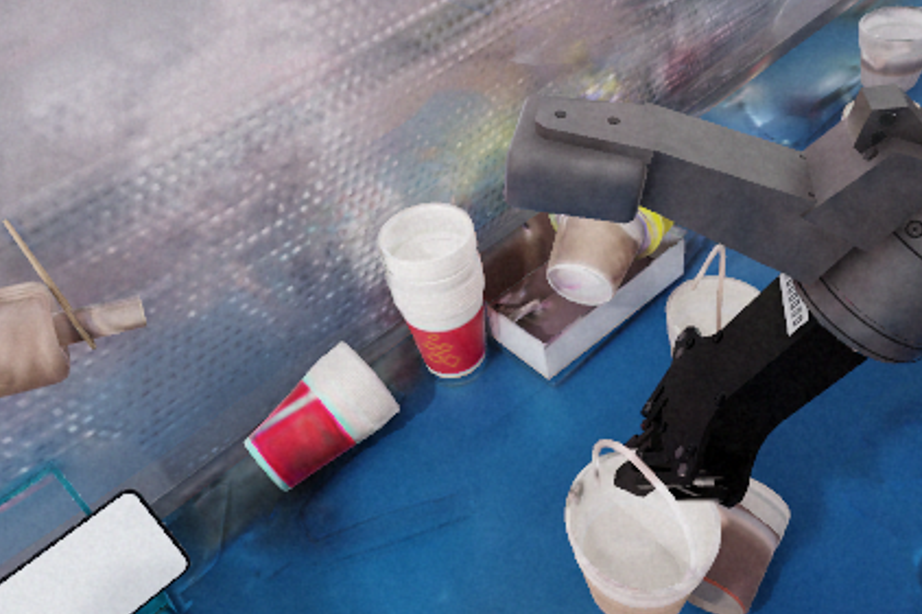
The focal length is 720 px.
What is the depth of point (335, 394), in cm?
54.9
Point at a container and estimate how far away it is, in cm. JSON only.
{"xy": [639, 564], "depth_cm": 39.6}
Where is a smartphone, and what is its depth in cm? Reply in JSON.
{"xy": [121, 549], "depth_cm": 50.0}
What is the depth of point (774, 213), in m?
0.240
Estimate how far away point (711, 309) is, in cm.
56.5
